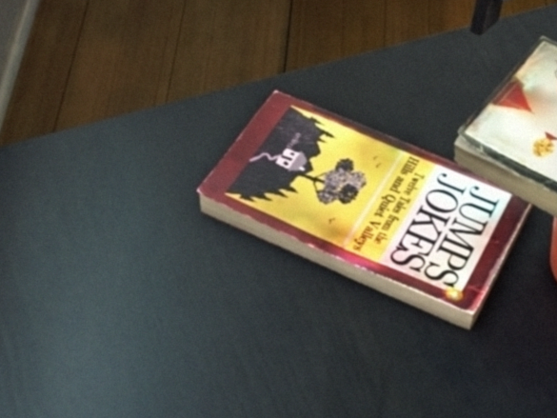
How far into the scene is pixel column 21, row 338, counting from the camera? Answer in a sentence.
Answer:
The camera is separated from pixel column 21, row 338 by 25.1 inches.
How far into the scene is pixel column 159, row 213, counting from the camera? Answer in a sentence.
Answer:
The camera is separated from pixel column 159, row 213 by 27.3 inches.
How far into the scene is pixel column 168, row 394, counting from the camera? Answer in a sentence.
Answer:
The camera is separated from pixel column 168, row 394 by 24.2 inches.
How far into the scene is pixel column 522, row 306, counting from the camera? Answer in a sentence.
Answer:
The camera is separated from pixel column 522, row 306 by 25.5 inches.
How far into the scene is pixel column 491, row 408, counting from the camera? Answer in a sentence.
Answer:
The camera is separated from pixel column 491, row 408 by 23.8 inches.
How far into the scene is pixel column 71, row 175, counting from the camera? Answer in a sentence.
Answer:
The camera is separated from pixel column 71, row 175 by 28.1 inches.
